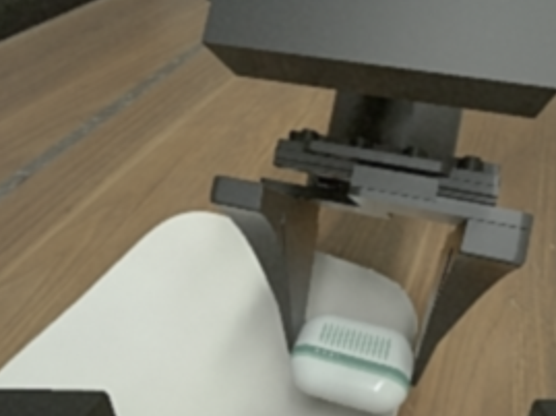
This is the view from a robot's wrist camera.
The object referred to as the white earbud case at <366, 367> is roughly 6 centimeters long.
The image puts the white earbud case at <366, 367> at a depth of 23 centimeters.
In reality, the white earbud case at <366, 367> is 4 centimeters wide.
